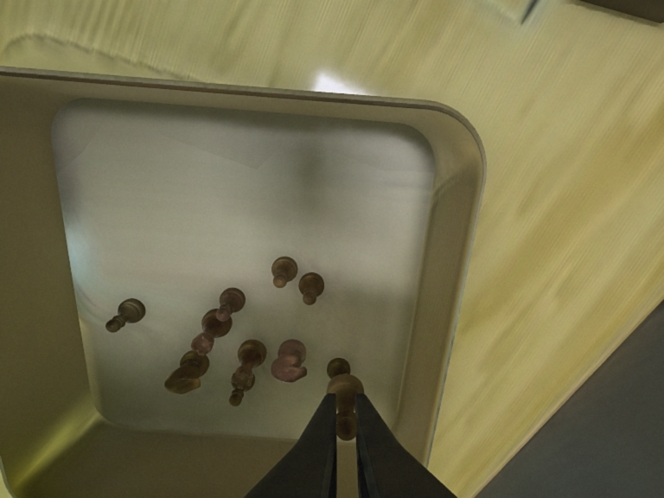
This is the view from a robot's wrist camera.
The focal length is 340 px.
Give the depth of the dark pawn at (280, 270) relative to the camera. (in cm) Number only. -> 16
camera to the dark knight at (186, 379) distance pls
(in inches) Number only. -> 7
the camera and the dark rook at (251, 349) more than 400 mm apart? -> Nope.
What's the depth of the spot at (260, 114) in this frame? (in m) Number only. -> 0.15
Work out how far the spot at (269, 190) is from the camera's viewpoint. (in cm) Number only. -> 16
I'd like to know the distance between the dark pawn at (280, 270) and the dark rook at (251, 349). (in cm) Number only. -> 5
